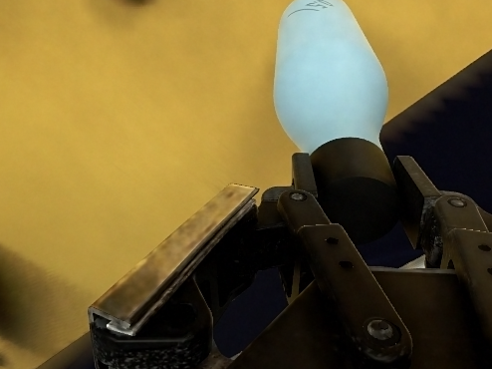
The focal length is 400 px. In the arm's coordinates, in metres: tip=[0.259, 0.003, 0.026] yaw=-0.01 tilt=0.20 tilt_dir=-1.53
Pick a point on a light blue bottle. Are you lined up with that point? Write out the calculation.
Light blue bottle: pixel (344, 82)
Spot straight below the gripper: (345, 167)
Gap right in the picture ≈ 0.003 m
Gap up in the picture ≈ 0.021 m
Picture right, in the arm's axes = (cos(yaw), sin(yaw)) = (cos(-0.01), sin(-0.01)) = (1.000, -0.010)
Picture up, in the arm's axes = (-sin(yaw), cos(yaw)) = (0.010, 1.000)
Move = gap right × picture right + gap up × picture up = 0.003 × (1.000, -0.010) + 0.021 × (0.010, 1.000) = (0.003, 0.021) m
Target = tip + move = (0.259, 0.003) + (0.003, 0.021) = (0.262, 0.024) m
Length of the move = √(0.003² + 0.021²) = 0.021 m
Lined up (within 0.02 m)? 0.021 ≥ 0.02, so no
